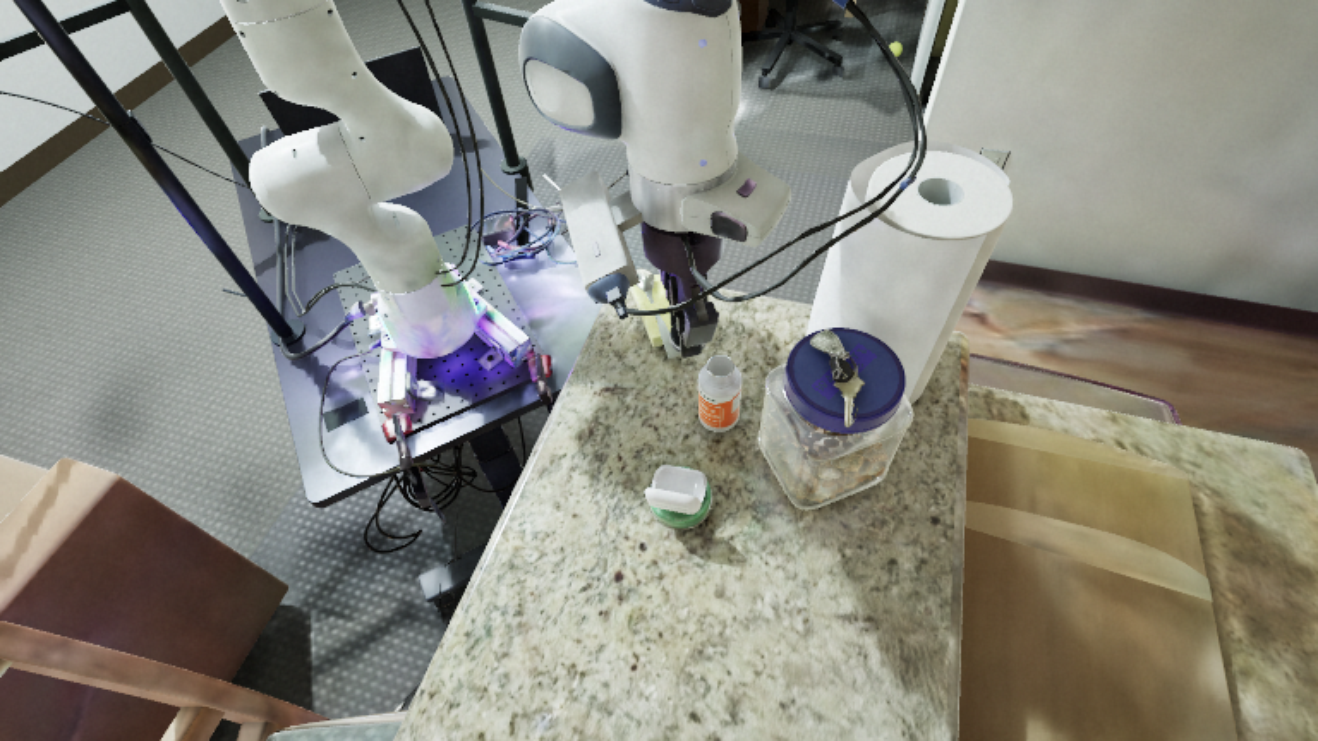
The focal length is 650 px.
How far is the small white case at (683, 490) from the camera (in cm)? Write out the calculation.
Actual span ≈ 6.0 cm
Edges: (652, 484), (705, 494)
Apparent span = √((705 - 652)² + (494 - 484)²) = 54 px
Depth = focal length × actual span / apparent span = 650 × 6.0 / 54 = 72.2 cm
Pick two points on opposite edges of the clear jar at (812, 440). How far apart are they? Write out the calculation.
Actual span ≈ 14.2 cm
Edges: (760, 426), (890, 462)
Apparent span = √((890 - 760)² + (462 - 426)²) = 135 px
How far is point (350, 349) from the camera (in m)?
1.208
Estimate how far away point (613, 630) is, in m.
0.660
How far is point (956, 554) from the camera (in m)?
0.688
